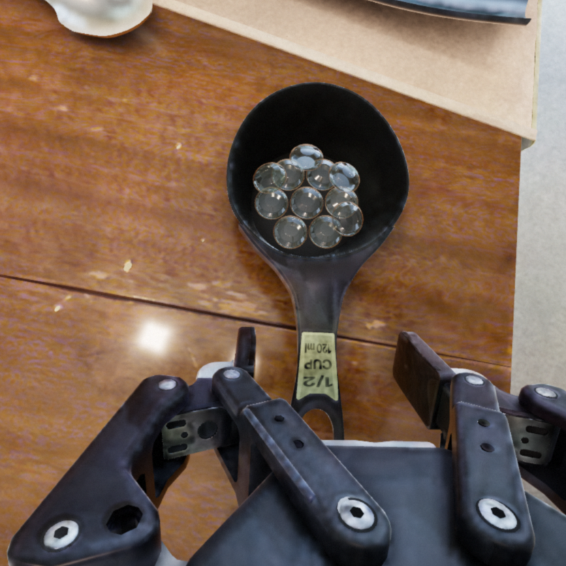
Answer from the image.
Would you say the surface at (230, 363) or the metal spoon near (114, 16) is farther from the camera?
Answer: metal spoon near (114, 16)
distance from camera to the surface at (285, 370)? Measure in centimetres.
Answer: 19.3
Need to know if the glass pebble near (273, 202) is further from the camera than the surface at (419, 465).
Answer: Yes.
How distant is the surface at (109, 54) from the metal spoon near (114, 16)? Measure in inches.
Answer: 0.9
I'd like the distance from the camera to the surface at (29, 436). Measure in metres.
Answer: 0.176
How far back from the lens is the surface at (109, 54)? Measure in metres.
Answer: 0.223
